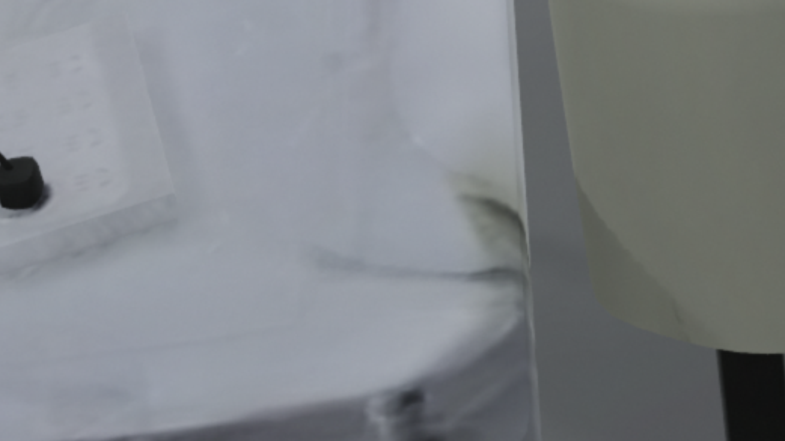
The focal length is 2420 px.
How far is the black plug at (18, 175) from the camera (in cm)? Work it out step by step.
Physical size ≈ 3.0 cm
Edges: (18, 156), (18, 209)
Size in pixels = 209 - 156 = 53 px
Depth = focal length * physical size / size in pixels = 2420 * 3.0 / 53 = 137.0 cm
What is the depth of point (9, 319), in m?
1.306
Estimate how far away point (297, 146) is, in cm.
139.3
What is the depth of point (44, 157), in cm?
138.9
